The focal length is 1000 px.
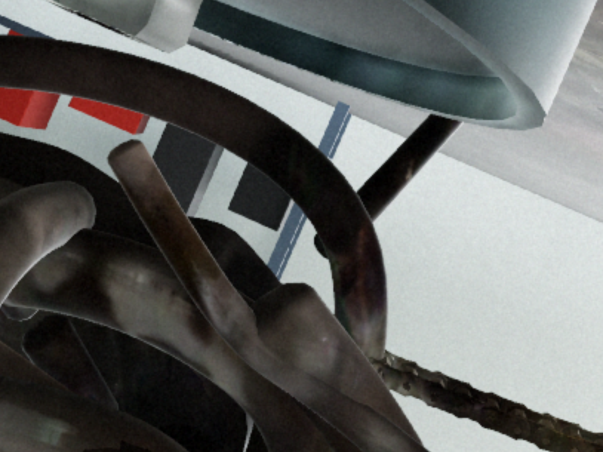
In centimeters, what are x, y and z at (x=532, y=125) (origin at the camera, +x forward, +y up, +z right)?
(7.4, 0.7, 1.7)

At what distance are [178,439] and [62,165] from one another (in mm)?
139

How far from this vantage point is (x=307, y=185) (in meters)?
0.427

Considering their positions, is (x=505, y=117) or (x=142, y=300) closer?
(x=505, y=117)

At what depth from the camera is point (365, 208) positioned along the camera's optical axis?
1.442 feet

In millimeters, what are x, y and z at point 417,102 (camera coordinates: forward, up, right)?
(99, 12, 11)

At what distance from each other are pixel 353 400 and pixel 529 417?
172 millimetres

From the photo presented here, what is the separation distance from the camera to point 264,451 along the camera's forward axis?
1.555 ft

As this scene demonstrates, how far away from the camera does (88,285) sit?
0.301 m

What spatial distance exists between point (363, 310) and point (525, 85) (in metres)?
0.383

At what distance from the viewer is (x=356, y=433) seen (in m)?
0.301

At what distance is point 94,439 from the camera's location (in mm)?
251

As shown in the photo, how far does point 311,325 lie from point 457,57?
0.715 feet

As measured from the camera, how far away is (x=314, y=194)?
0.428m

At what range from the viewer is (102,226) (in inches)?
16.02

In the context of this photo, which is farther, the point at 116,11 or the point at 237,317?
the point at 237,317

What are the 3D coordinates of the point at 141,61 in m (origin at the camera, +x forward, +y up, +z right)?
(0.433, 0.071, -0.069)

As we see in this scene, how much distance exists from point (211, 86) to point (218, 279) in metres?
0.158

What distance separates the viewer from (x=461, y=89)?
9.2 cm

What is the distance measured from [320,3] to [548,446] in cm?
38.4

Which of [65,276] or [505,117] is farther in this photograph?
[65,276]
